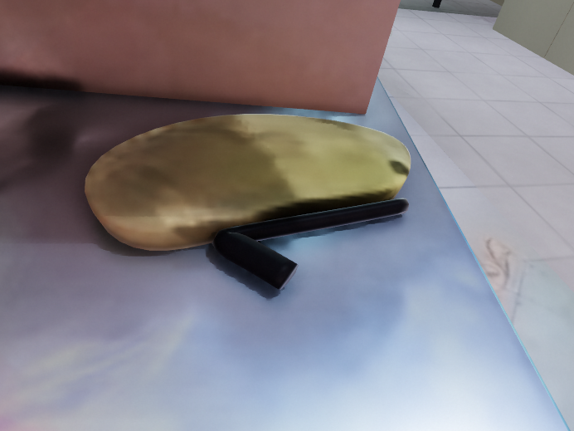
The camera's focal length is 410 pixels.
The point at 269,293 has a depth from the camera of 129 millimeters.
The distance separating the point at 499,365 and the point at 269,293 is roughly 72 millimeters.
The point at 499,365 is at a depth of 120 millimeters.
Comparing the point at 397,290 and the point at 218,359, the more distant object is the point at 397,290.
